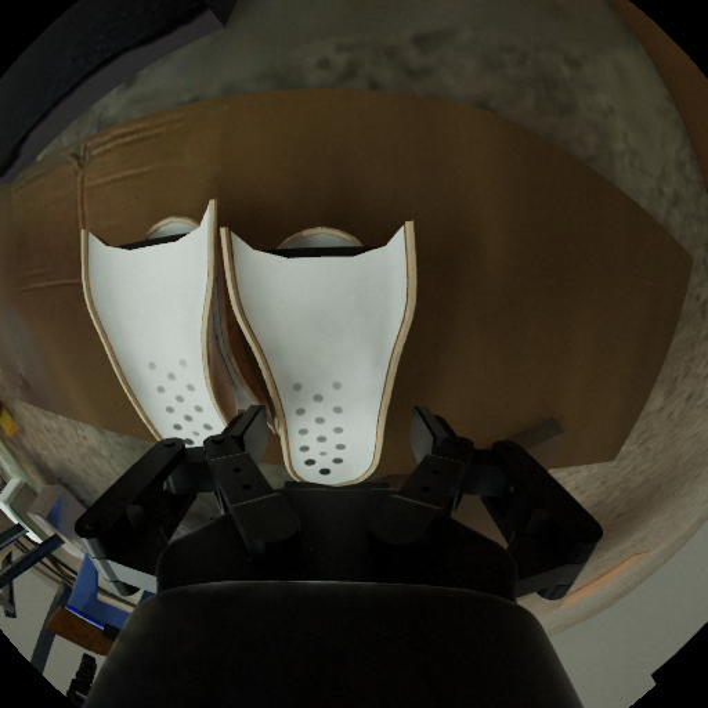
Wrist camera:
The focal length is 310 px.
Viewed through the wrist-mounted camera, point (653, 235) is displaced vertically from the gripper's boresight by 5.5 inches up.
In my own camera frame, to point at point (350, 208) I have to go up.
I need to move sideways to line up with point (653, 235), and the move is 11.7 inches right.
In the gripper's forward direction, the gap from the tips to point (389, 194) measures 2.1 inches.
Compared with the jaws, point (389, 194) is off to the right.
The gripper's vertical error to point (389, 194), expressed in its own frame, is 5.1 inches up.
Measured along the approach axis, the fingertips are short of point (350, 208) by 2.2 inches.
